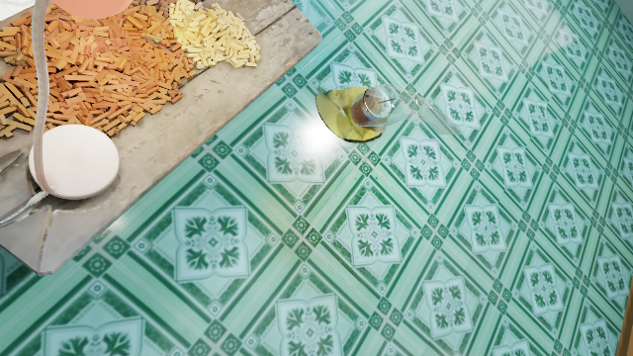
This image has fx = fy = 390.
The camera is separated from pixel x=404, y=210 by 1.148 metres.
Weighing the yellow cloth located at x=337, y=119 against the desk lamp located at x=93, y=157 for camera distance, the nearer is the desk lamp.
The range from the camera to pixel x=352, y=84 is 1.191 metres.
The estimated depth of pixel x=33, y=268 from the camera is 0.458 metres.
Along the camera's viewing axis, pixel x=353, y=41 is 1.243 metres out.
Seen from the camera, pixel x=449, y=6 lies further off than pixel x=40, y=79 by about 1.204 metres.
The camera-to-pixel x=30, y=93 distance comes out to 0.504 metres.
